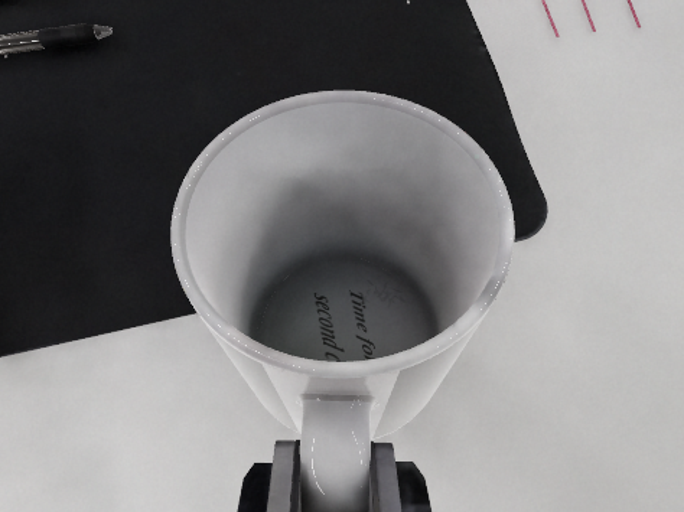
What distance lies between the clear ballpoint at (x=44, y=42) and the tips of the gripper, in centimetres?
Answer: 29 cm away.
